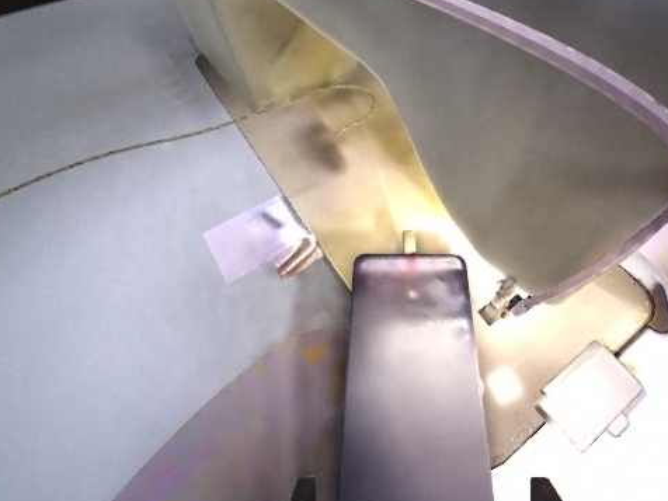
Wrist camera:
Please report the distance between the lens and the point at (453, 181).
about 6.0 in

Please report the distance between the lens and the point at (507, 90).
about 3.9 in

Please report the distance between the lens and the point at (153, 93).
about 15.7 in

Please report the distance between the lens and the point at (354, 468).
about 8.1 in

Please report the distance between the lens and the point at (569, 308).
about 9.3 in

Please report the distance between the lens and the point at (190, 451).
about 9.2 in

